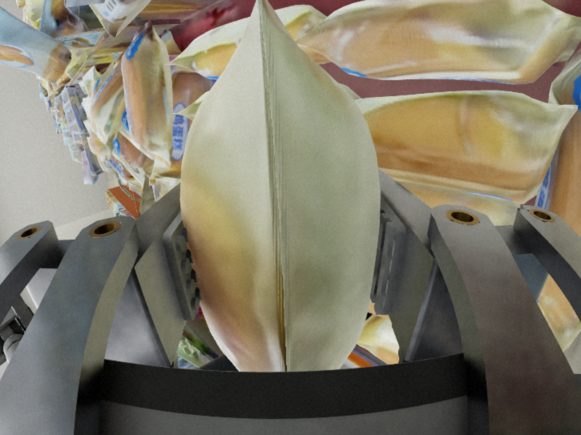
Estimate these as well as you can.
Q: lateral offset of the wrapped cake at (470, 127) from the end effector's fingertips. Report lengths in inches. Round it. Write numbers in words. Right by three inches
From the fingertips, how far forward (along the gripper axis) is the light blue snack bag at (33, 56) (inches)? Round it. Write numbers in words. Six inches
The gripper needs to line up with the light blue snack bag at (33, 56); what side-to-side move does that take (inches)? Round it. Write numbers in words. Left by ten inches
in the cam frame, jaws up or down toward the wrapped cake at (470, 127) Up
